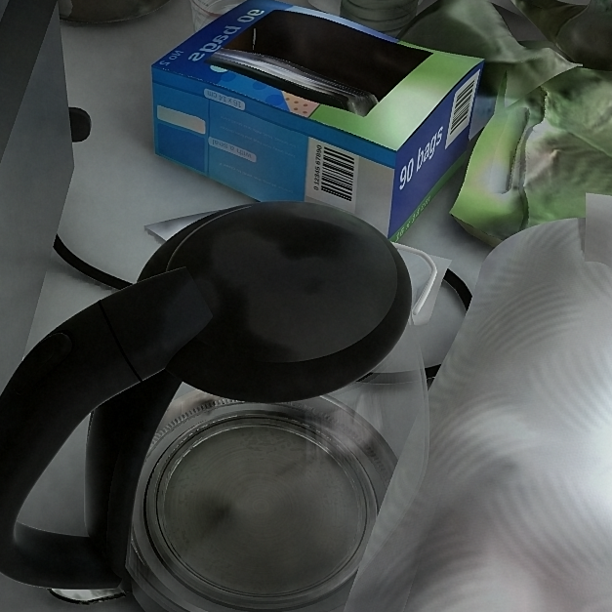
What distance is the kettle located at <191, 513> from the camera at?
454 millimeters
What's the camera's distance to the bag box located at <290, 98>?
704 millimeters
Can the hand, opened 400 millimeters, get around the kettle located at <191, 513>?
yes
